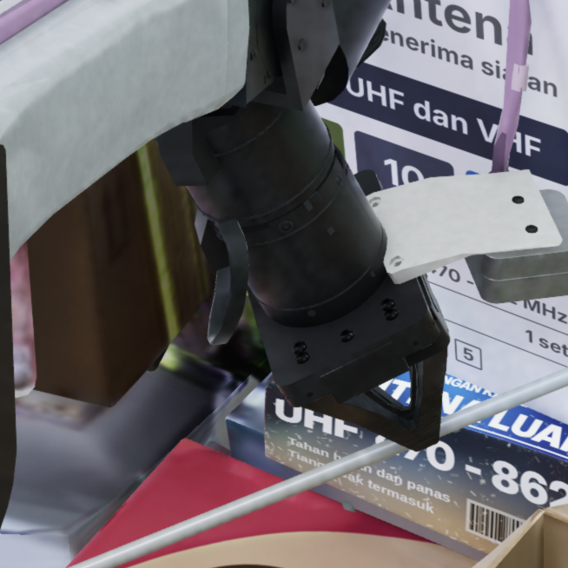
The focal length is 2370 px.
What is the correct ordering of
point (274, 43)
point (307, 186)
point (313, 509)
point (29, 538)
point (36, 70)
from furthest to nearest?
point (29, 538), point (313, 509), point (307, 186), point (274, 43), point (36, 70)

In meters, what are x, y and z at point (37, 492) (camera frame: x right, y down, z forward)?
(-0.142, 0.120, 1.364)

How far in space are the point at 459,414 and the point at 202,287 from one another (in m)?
0.41

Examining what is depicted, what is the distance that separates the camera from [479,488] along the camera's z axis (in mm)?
1103

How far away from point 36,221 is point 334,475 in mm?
333

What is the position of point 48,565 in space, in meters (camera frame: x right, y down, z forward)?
(-0.134, 0.160, 1.342)

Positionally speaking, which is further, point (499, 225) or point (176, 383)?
point (176, 383)

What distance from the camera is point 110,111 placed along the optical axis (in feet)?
2.37

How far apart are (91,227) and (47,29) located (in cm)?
52.2

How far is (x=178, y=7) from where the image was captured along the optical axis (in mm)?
750

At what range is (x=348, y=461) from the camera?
99.6 centimetres

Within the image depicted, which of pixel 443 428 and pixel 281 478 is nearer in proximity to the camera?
pixel 443 428

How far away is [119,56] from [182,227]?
24.26 inches

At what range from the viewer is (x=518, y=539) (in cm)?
99.1

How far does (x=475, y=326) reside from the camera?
1.08 meters

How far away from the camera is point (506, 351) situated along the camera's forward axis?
1080mm

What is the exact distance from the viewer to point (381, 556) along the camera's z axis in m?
1.18
